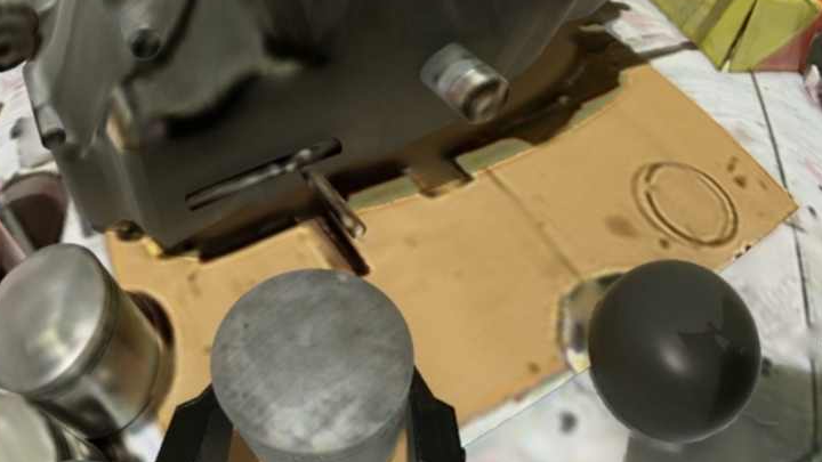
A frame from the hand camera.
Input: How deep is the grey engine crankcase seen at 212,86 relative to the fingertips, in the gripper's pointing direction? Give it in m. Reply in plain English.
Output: Ignoring sideways offset, the grey engine crankcase seen at 212,86 is ahead of the fingertips along the tool axis by 0.021 m.
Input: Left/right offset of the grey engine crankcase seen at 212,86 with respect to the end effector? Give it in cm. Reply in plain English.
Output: To be in line with the grey engine crankcase seen at 212,86, the fingertips should slide 3.3 cm to the left.
